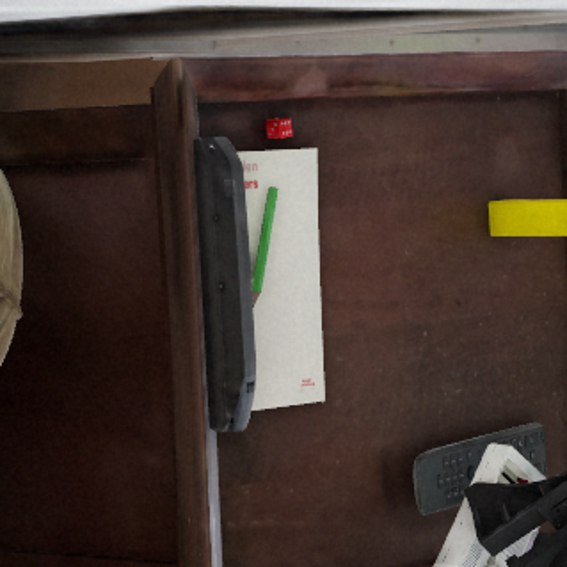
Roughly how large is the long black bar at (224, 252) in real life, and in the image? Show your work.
Real size ≈ 20.9 cm
Endpoints: (218, 136), (234, 431)
Size in the image = √((234 − 218)² + (431 − 136)²) = 295 px
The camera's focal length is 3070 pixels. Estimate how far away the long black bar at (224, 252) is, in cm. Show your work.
Distance = focal length × real size ÷ size in the image = 3070 × 20.9 ÷ 295 = 217.5 cm
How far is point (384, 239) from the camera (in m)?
2.37
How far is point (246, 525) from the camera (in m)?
2.25
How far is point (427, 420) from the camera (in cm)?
241.1
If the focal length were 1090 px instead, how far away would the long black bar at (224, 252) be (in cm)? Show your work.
Distance = focal length × real size ÷ size in the image = 1090 × 20.9 ÷ 295 = 77.2 cm
